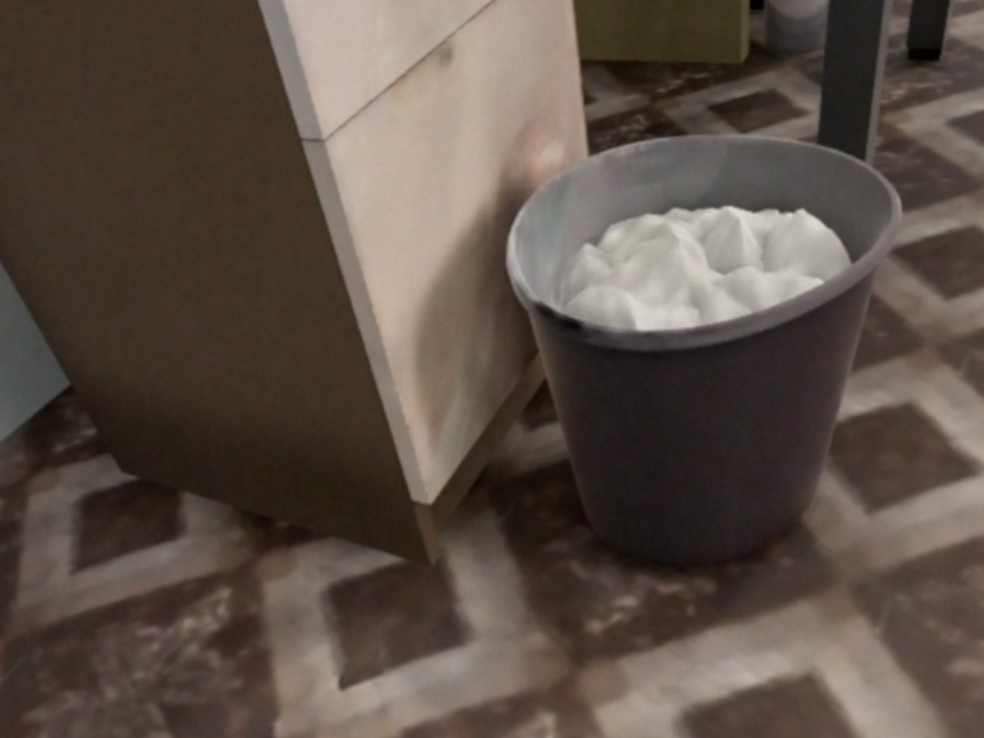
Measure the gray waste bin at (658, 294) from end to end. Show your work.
True size ≈ 29.3 cm
Opposite edges: (607, 544), (734, 135)
Size in pixels = √((734 - 607)² + (544 - 135)²) = 428 px
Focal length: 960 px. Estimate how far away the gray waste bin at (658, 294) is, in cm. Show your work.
Depth = focal length · true size / size in pixels = 960 · 29.3 / 428 = 65.7 cm
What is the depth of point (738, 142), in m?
0.65
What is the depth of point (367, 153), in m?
0.52
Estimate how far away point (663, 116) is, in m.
1.20
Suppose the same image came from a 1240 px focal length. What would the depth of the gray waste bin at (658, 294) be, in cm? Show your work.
Depth = focal length · true size / size in pixels = 1240 · 29.3 / 428 = 84.9 cm
